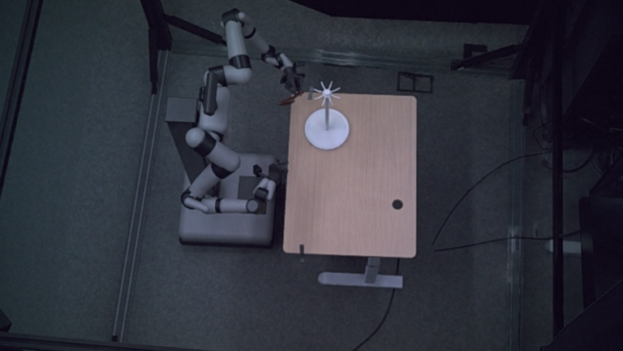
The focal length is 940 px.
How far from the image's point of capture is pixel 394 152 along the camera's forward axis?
439.6cm

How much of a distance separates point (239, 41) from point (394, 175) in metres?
0.994

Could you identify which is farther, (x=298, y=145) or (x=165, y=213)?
(x=165, y=213)

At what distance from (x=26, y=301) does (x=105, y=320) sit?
42.2 cm

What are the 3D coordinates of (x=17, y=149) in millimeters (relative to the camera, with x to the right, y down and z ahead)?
(-1592, -138, 5086)

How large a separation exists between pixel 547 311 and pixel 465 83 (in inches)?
52.12

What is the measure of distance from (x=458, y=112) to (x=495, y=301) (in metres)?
1.054

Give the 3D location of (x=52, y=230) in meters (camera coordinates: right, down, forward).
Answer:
(-1.359, 0.287, 4.926)

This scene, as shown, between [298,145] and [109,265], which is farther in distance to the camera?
[109,265]

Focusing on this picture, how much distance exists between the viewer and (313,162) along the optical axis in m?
4.382

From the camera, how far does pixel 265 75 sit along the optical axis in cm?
522.9

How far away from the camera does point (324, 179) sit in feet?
14.280

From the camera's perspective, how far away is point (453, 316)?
4.750 m

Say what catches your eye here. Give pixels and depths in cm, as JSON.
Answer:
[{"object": "white hook stand", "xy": [328, 125], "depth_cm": 438.4}]

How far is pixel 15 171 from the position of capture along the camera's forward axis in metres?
5.042

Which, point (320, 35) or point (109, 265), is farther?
point (320, 35)

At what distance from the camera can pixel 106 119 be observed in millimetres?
5143

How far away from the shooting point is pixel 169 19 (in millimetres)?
4995
